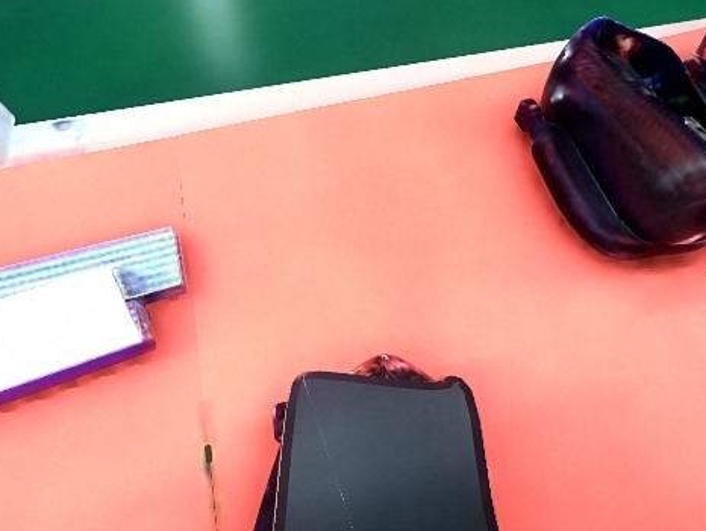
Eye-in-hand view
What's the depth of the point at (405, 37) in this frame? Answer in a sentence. The range from the camera to the point at (405, 37) is 28.1 cm.
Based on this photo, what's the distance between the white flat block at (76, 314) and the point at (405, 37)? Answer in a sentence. From the white flat block at (76, 314) to the point at (405, 37) it is 25.0 cm.
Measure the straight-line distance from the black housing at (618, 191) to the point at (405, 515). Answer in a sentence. Taking depth into account, the black housing at (618, 191) and the point at (405, 515) are 15.4 cm apart.
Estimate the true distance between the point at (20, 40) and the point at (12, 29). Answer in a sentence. The distance from the point at (20, 40) to the point at (12, 29) is 1.3 cm.
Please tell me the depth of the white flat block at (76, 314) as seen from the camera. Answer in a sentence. The distance from the camera to the white flat block at (76, 314) is 15.2 cm.
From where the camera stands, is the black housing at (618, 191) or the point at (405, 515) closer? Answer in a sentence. Checking the black housing at (618, 191) against the point at (405, 515), the one with less depth is the point at (405, 515).
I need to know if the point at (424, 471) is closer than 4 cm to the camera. No
